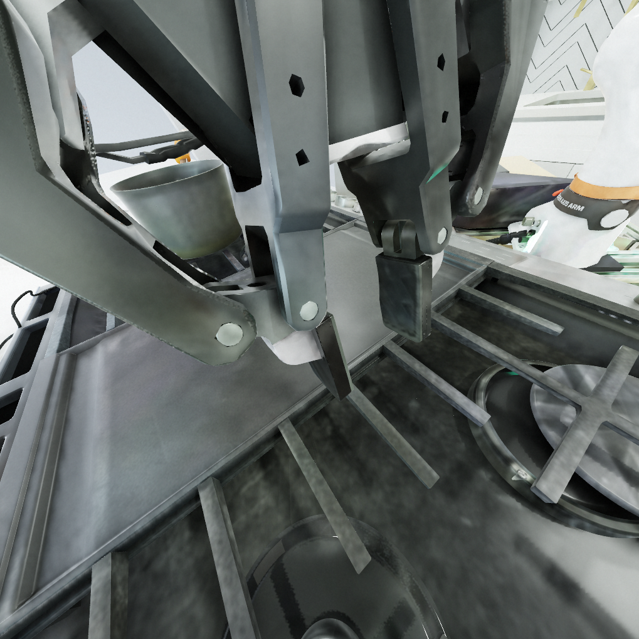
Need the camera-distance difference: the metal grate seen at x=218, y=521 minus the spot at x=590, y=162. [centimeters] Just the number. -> -28.2
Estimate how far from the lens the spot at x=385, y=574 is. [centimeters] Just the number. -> 13.4
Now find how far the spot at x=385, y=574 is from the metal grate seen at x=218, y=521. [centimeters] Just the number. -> 10.9
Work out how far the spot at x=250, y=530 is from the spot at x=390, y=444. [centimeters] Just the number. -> 12.4
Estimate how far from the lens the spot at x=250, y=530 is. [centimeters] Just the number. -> 16.1
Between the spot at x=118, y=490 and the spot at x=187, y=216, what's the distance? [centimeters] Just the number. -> 31.9
